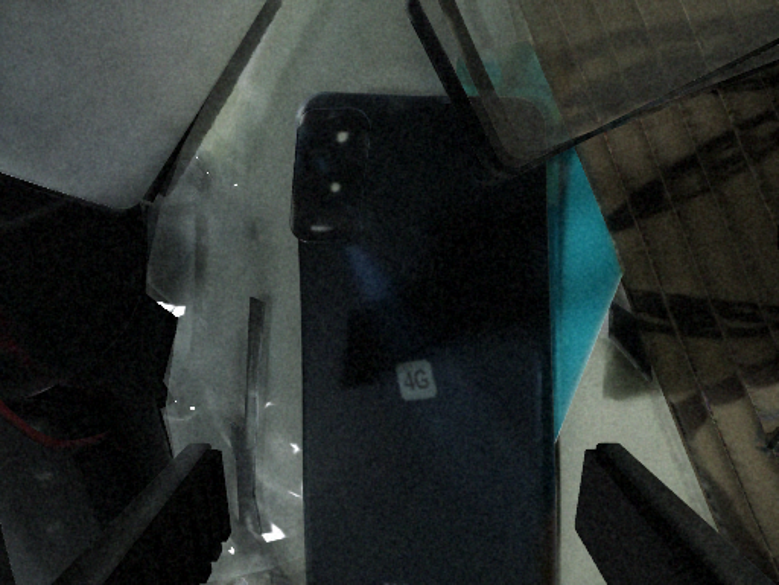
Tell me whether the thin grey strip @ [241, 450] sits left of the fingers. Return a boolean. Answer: True
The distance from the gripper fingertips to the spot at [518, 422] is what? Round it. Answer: 4 centimetres
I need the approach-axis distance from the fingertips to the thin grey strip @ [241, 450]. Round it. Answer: 4 centimetres
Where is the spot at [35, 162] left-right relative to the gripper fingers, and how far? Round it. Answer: Left by 11 centimetres
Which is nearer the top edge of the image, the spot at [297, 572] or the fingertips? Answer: The fingertips
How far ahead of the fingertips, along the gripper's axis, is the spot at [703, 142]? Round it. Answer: 3 centimetres
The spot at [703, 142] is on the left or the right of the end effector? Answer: Right
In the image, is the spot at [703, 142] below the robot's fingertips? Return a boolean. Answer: False
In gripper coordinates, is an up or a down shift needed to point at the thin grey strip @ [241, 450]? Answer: Down
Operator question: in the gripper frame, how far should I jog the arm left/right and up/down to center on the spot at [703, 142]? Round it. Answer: Right by 9 centimetres / up by 8 centimetres
